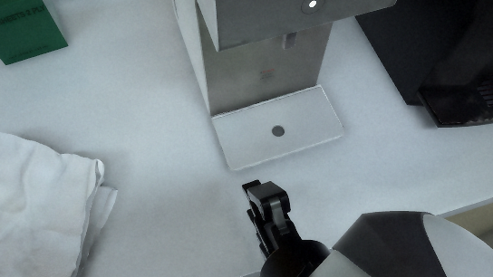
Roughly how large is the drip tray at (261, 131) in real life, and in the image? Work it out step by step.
True size ≈ 18.2 cm
Edge pixels: (220, 145), (333, 108)
Size in pixels = √((333 - 220)² + (145 - 108)²) = 119 px
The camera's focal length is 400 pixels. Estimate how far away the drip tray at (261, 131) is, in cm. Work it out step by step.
Depth = focal length · true size / size in pixels = 400 · 18.2 / 119 = 61.2 cm
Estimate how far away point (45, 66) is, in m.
0.703
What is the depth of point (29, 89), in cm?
68.4
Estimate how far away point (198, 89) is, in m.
0.668
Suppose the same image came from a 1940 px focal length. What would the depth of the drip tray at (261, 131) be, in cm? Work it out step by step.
Depth = focal length · true size / size in pixels = 1940 · 18.2 / 119 = 296.7 cm
